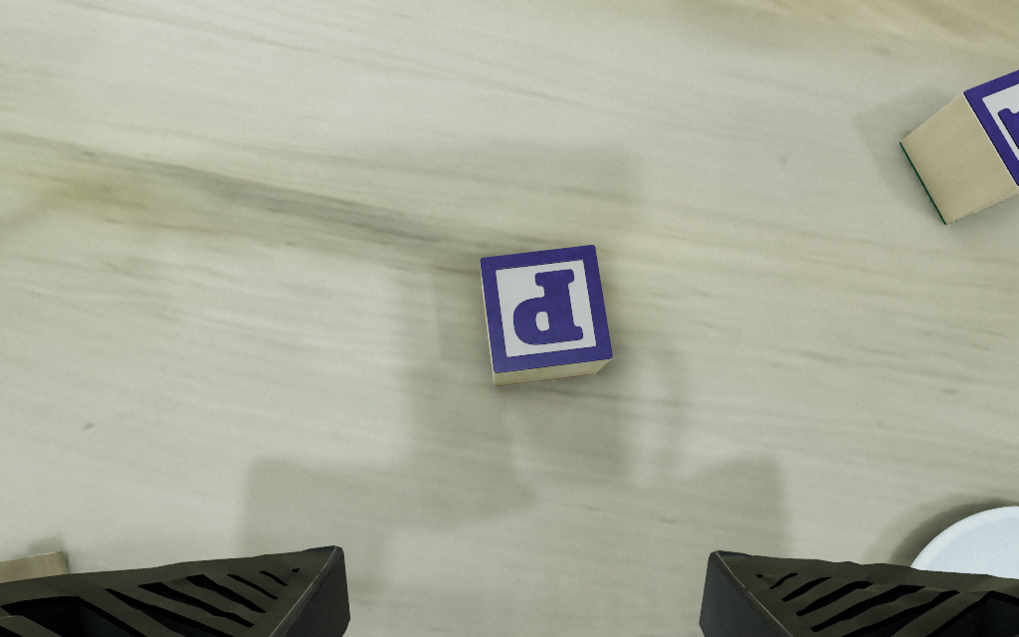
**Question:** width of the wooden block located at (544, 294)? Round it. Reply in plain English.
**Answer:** The span of the wooden block located at (544, 294) from edge to edge is 3 cm.

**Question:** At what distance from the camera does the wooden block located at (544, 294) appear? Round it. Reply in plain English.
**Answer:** The wooden block located at (544, 294) lies at roughly 17 cm from the camera.

